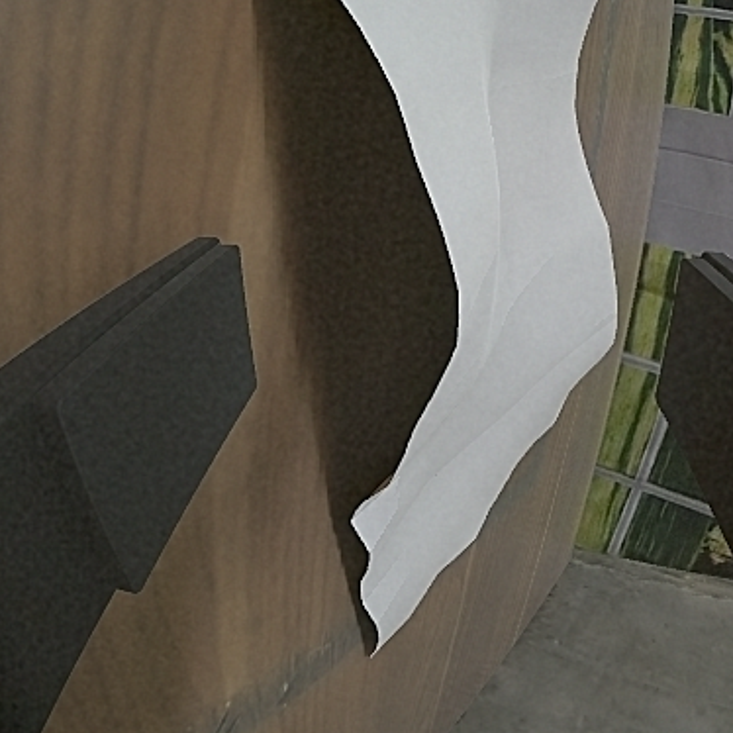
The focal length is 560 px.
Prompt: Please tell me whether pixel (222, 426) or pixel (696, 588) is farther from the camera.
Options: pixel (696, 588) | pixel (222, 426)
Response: pixel (696, 588)

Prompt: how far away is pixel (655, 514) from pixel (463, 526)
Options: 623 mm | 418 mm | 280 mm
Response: 418 mm

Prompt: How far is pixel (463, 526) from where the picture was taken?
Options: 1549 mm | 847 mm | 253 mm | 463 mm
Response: 253 mm

